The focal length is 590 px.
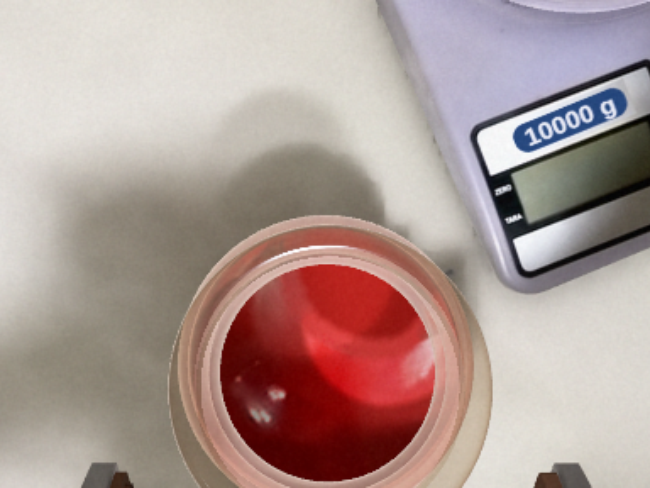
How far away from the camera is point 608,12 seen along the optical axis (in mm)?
212

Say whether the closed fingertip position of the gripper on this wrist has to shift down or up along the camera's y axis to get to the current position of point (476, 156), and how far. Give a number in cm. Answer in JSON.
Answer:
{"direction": "up", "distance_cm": 7.3}

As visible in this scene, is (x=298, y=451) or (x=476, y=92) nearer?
(x=298, y=451)

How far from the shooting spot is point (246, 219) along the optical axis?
0.742ft

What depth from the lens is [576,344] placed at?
226mm

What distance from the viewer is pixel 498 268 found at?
217mm

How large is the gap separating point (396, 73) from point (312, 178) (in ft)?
0.177

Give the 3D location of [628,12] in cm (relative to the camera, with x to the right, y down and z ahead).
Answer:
(10.8, -8.2, 21.3)

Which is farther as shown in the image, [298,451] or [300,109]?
[300,109]

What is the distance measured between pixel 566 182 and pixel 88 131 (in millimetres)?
180

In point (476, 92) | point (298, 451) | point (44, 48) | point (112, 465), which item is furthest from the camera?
point (44, 48)

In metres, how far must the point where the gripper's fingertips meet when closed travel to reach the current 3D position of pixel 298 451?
0.017

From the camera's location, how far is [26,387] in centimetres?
21.8

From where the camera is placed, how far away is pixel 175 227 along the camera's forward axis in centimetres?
22.5

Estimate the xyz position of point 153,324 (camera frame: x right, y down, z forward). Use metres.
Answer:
(-0.065, 0.030, 0.221)

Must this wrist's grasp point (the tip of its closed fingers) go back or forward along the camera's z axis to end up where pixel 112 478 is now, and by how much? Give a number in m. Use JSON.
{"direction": "back", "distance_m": 0.018}

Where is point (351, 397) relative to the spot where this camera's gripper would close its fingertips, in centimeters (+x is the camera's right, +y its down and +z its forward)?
(0.5, -0.7, 1.6)

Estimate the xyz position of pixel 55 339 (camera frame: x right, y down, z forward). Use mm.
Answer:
(-102, 36, 219)

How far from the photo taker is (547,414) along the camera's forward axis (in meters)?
0.223

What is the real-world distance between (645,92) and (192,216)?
0.172 m

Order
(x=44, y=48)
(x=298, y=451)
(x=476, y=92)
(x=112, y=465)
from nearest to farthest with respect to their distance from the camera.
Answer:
(x=112, y=465) < (x=298, y=451) < (x=476, y=92) < (x=44, y=48)

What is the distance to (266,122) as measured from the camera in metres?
0.230

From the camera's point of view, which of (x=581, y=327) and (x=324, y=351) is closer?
(x=324, y=351)

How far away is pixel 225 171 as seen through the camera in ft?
0.744

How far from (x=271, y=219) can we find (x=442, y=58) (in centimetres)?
8.5

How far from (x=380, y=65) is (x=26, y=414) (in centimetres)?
19.1

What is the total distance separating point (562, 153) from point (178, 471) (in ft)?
0.597
